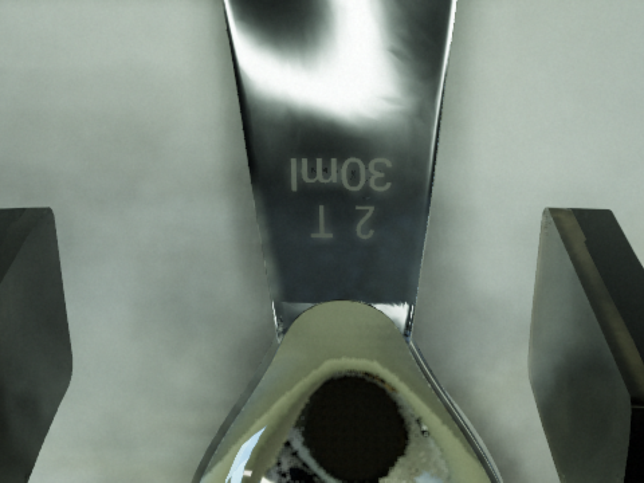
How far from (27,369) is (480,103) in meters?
0.067

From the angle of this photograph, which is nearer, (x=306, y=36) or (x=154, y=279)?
(x=306, y=36)

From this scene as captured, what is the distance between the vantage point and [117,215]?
0.475ft

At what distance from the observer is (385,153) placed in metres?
0.126

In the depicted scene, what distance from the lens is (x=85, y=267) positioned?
0.493 feet

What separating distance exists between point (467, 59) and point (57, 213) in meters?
0.061

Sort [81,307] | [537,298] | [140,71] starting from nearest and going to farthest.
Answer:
[537,298] < [140,71] < [81,307]

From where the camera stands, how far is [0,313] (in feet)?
0.303

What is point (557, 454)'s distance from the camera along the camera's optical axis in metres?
0.101

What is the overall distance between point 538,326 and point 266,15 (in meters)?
0.048

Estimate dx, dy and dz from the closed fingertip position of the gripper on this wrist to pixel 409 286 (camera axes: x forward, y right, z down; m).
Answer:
(0.016, 0.014, 0.002)

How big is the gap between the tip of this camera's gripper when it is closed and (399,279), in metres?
0.020

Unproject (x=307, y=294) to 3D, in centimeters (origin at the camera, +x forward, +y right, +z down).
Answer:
(13.4, -0.2, 0.7)

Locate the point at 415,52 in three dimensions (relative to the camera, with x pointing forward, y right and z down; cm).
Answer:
(12.2, 1.1, -2.2)

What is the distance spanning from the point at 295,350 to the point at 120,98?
0.140ft

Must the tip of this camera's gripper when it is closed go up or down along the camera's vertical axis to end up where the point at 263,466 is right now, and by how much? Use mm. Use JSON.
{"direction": "down", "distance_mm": 32}

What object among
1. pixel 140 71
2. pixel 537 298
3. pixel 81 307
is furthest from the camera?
pixel 81 307

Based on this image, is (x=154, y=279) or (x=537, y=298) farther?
(x=154, y=279)

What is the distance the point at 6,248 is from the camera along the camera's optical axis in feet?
0.322

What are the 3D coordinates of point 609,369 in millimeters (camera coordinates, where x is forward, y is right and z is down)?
(82, 23, 10)

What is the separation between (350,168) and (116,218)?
38 millimetres

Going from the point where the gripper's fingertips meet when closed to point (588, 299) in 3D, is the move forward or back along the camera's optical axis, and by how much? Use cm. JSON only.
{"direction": "back", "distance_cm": 2.7}

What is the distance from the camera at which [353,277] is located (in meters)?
0.132

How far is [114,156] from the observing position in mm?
139

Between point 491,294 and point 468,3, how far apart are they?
4.7 cm

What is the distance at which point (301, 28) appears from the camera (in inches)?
4.80

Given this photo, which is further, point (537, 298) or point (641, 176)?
point (641, 176)
